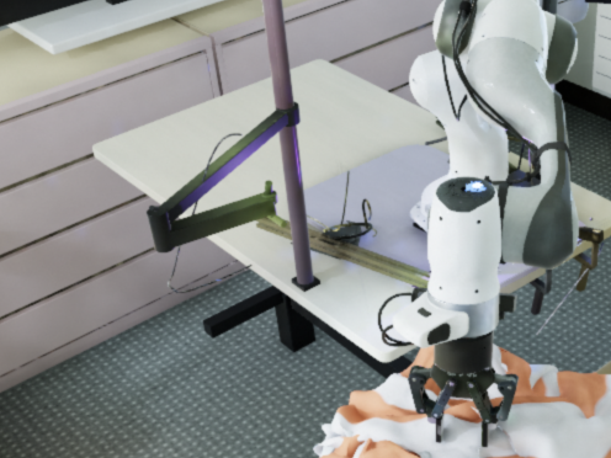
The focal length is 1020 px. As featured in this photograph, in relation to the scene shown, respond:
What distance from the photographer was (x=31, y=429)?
2.835 m

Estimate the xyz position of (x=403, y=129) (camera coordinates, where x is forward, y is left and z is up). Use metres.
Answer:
(2.520, -0.242, 0.241)

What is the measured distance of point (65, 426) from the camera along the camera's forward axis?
2.827 metres

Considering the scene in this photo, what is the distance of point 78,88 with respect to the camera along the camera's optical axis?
2766mm

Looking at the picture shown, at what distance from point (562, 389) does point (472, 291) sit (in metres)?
0.354

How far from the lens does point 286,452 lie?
264.2cm

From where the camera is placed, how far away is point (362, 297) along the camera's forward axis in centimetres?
197.6

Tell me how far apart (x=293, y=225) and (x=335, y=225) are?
188mm

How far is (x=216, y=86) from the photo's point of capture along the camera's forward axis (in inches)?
118.81

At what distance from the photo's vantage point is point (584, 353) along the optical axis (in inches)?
111.27

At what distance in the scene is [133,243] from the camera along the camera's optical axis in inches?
120.28

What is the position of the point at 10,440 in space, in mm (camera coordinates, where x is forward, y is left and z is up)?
(2808, 772, -564)

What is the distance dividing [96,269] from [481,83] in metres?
1.868

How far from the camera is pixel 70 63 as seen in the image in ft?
9.437

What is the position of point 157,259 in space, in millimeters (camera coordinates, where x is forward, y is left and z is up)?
(3127, 431, -95)
